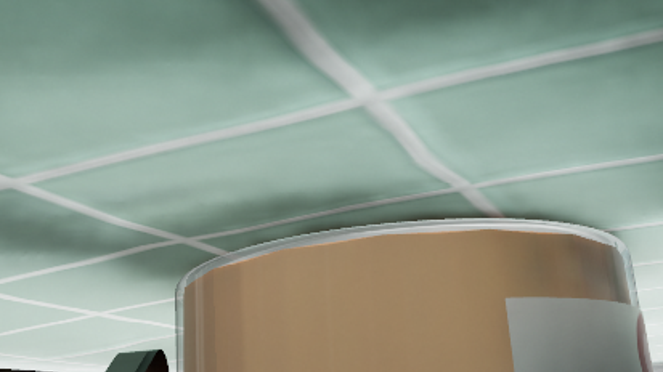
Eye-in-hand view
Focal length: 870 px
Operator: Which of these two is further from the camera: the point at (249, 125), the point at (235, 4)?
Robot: The point at (249, 125)
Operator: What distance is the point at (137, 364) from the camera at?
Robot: Roughly 13.4 centimetres
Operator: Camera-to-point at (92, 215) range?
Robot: Roughly 11.9 centimetres
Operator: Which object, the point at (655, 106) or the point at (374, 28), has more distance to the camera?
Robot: The point at (655, 106)
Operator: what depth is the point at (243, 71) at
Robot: Roughly 7.8 centimetres
